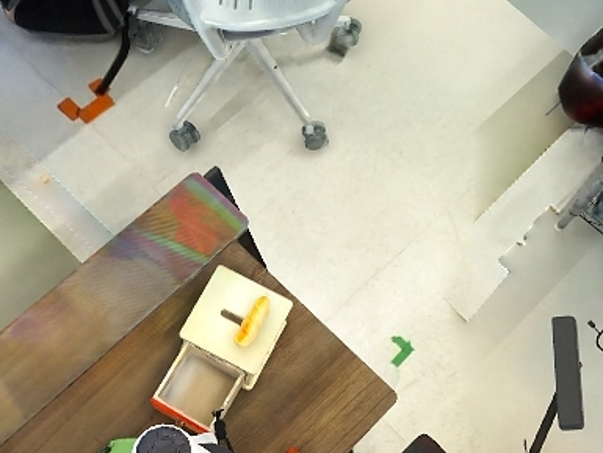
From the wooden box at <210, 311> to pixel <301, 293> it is 0.93 m.
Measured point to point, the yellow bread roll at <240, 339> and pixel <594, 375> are 1.34 m apart.
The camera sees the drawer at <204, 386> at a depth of 1.61 m.
